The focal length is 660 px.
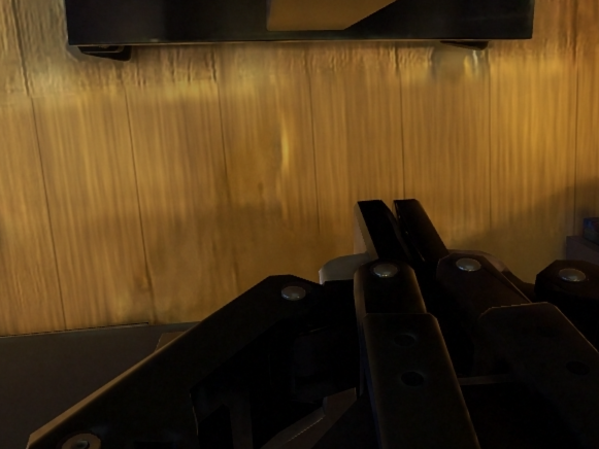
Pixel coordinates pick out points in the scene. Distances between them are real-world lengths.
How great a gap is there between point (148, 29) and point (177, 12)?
0.042 metres

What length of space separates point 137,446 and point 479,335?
56 millimetres

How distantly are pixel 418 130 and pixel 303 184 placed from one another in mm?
196

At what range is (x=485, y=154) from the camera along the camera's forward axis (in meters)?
1.024

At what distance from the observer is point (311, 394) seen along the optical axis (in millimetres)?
121

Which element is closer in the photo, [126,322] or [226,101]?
[226,101]

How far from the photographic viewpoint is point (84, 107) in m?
0.977

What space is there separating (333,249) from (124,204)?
333 mm

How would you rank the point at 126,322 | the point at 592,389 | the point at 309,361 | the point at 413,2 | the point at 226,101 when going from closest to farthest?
the point at 592,389, the point at 309,361, the point at 413,2, the point at 226,101, the point at 126,322

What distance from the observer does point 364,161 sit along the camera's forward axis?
3.335ft

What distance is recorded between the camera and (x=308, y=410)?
12.4 centimetres

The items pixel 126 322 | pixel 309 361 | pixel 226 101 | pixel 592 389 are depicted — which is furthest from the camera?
pixel 126 322

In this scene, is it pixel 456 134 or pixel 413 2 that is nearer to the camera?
pixel 413 2

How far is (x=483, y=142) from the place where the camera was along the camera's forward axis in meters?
1.020

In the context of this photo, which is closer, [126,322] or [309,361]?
[309,361]

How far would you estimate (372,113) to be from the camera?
100.1cm

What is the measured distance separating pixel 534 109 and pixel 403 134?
207 millimetres

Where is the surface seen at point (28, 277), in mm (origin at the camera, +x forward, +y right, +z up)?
(1028, -423, -83)

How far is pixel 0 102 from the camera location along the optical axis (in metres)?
0.969

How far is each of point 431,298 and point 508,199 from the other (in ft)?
3.137

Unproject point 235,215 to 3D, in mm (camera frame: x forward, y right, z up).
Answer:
(1024, -100, 14)

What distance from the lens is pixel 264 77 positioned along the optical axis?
98.2cm

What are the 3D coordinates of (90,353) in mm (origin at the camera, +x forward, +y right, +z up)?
(282, -90, -56)
